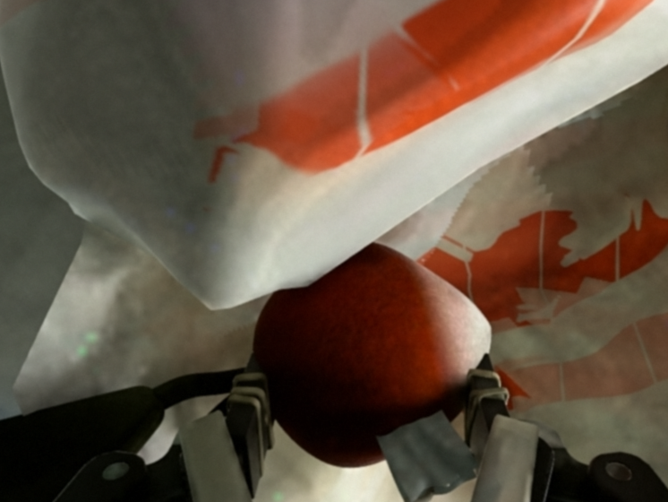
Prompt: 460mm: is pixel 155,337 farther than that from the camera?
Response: No

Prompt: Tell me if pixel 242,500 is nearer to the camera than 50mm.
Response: No

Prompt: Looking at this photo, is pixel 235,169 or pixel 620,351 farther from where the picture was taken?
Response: Pixel 620,351

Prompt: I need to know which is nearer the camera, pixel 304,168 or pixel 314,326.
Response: Pixel 304,168

